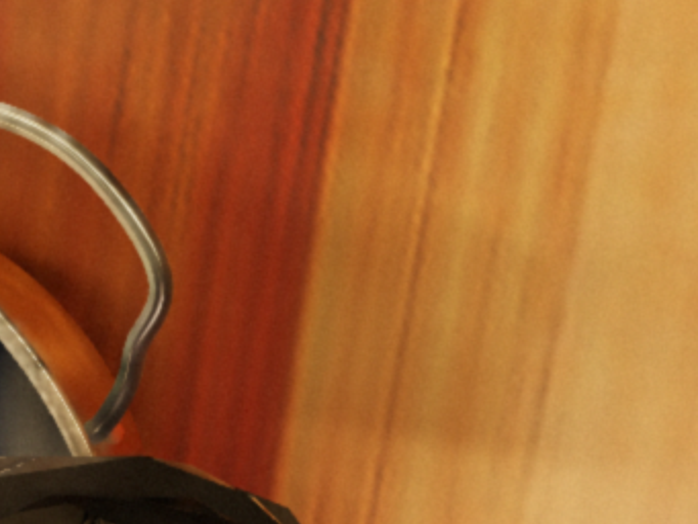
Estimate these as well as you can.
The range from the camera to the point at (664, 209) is 168 mm.
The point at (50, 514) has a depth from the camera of 162 mm.
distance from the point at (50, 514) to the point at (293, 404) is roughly 34 mm
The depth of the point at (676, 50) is 165 mm.
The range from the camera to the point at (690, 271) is 168 mm.
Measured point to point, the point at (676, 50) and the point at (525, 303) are 33 mm apart.
